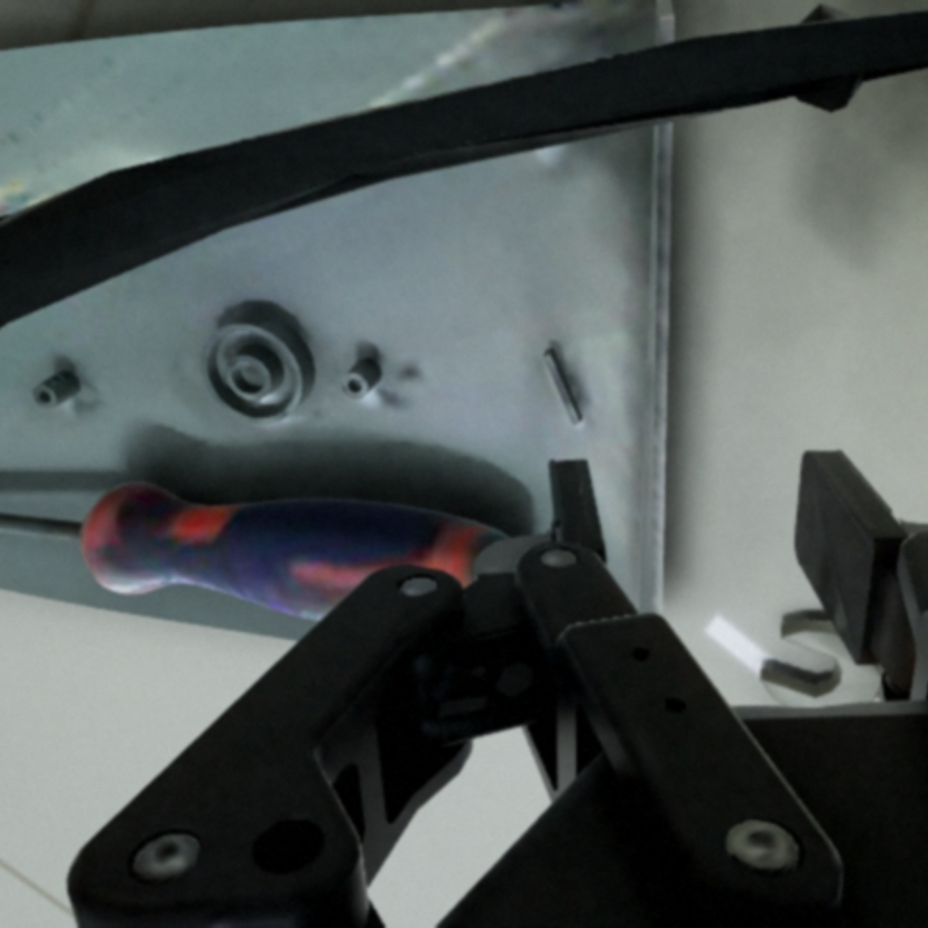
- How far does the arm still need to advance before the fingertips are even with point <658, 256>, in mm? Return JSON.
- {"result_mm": 16}
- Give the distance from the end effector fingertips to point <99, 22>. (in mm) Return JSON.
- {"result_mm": 190}
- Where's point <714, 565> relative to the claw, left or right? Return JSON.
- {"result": "right"}
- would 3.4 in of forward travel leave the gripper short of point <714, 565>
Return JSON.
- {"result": false}
